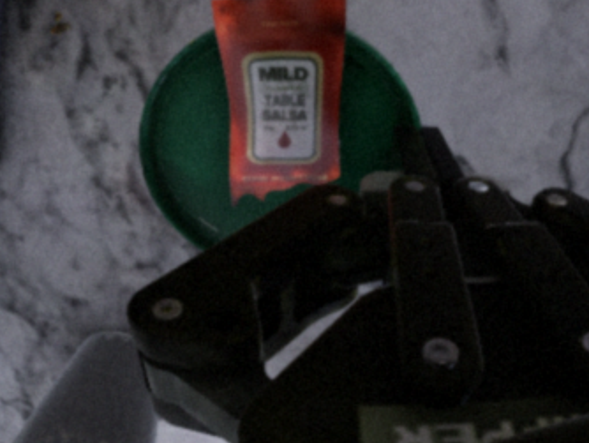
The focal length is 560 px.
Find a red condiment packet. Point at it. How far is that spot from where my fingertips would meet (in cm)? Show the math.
Where the fingertips would meet: at (411, 156), depth ≈ 17.2 cm
Red condiment packet: at (293, 78), depth ≈ 15.0 cm
Forward = object depth - fingertip depth = 15.0 - 17.2 = -2.2 cm
Right of the fingertips ≈ -3.6 cm
Down from the fingertips ≈ -1.9 cm
Straight-line distance = √(forward² + right² + down²) = √((-2.2)² + (-3.6)² + (-1.9)²) = 4.6 cm
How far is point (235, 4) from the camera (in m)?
0.140
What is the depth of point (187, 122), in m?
0.167
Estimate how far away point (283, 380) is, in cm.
8.1
